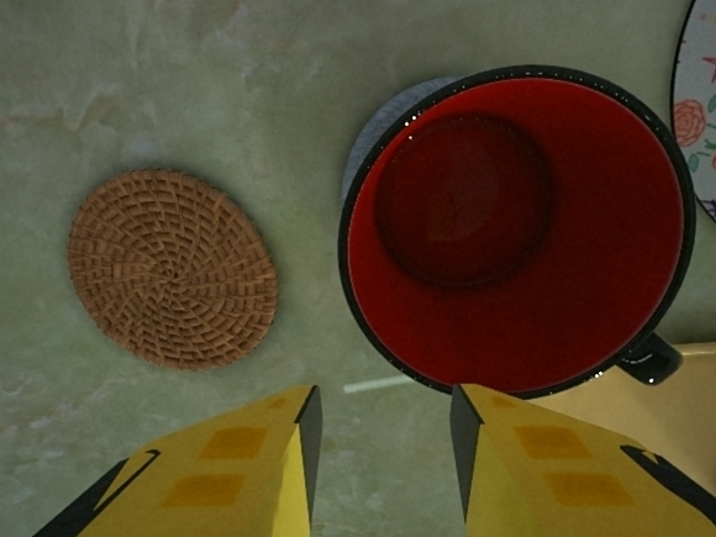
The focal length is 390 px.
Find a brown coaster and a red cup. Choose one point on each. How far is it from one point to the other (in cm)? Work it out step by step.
Brown coaster: pixel (146, 241), depth ~ 19.2 cm
Red cup: pixel (583, 193), depth ~ 14.2 cm
Offset across the image ~ 18.8 cm
Depth offset = 19.2 - 14.2 = 5.0 cm
Total distance = sqrt(offset across the image**2 + depth offset**2) = sqrt(18.8**2 + 5.0**2) = 19.5 cm
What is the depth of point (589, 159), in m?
0.128
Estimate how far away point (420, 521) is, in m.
0.259
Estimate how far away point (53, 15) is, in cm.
16.6
